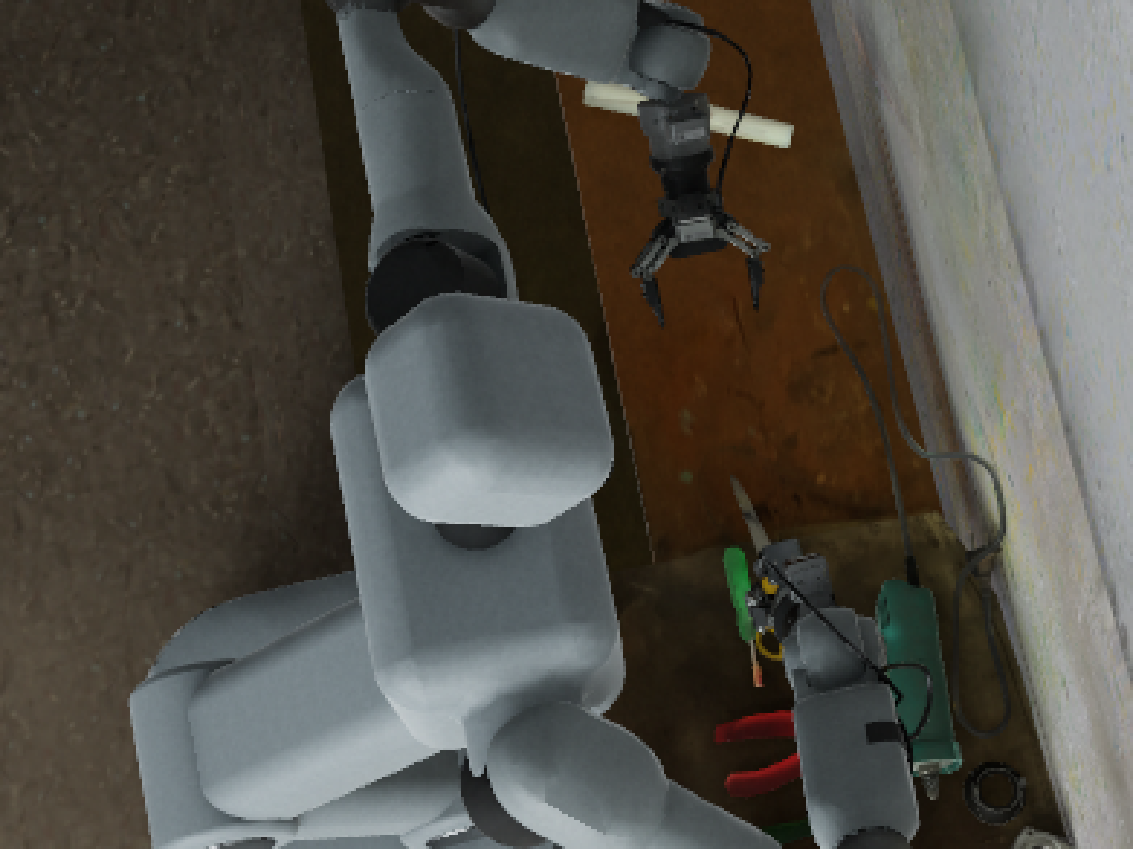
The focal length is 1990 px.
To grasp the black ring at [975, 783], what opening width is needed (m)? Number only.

0.07

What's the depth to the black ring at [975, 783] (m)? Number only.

2.18

